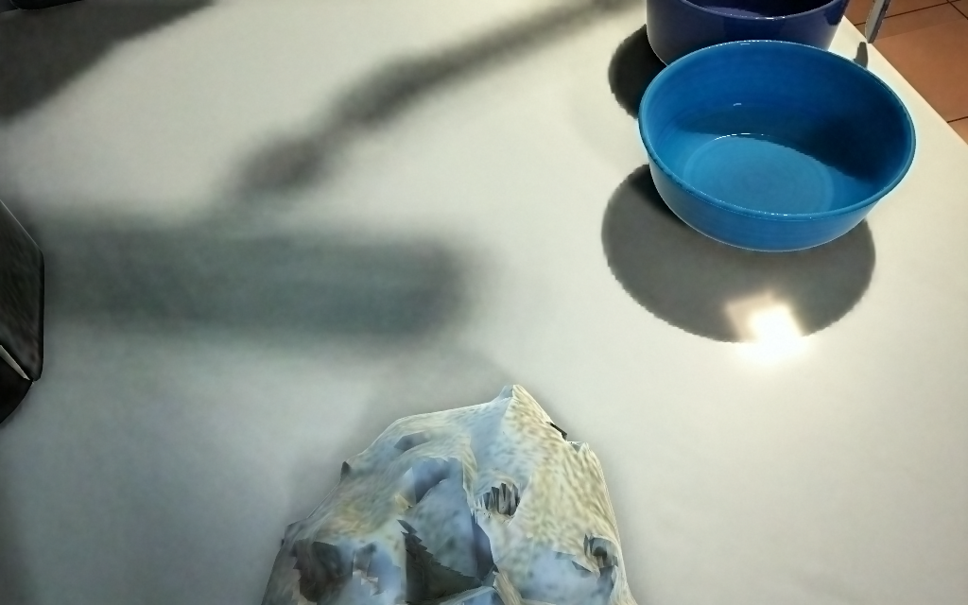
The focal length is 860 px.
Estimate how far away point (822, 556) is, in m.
0.303
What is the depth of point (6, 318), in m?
0.353
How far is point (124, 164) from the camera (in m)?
0.451
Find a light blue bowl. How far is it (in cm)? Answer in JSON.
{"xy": [776, 137], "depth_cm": 42.7}
